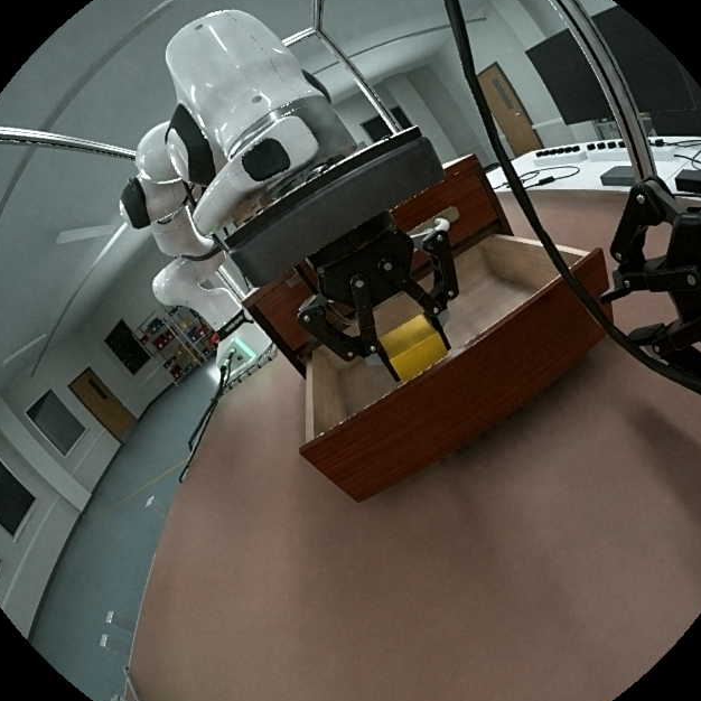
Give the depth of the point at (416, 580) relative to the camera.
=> Around 7.2 inches.
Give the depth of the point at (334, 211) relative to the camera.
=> Around 5.2 inches.
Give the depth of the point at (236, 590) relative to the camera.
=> Around 10.0 inches.
